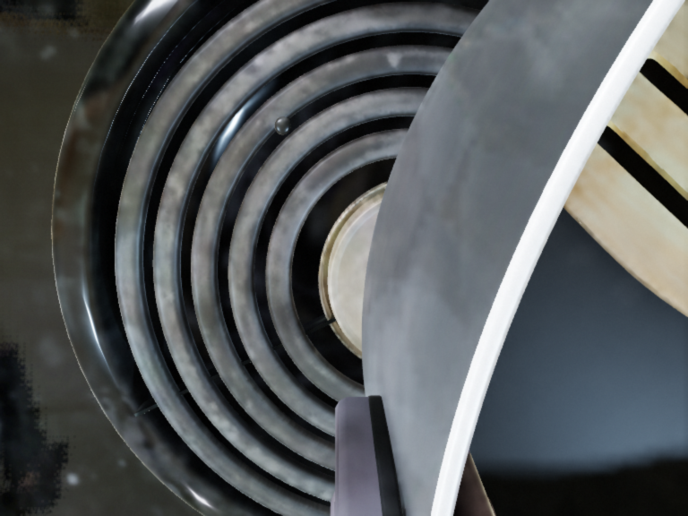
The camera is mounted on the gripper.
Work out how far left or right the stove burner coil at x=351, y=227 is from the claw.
left by 0.5 centimeters
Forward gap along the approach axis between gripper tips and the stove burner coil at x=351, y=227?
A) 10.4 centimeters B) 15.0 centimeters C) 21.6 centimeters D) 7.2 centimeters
A
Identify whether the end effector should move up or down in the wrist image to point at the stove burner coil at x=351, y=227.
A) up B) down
A
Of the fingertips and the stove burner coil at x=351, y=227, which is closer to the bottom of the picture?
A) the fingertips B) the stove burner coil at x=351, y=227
A
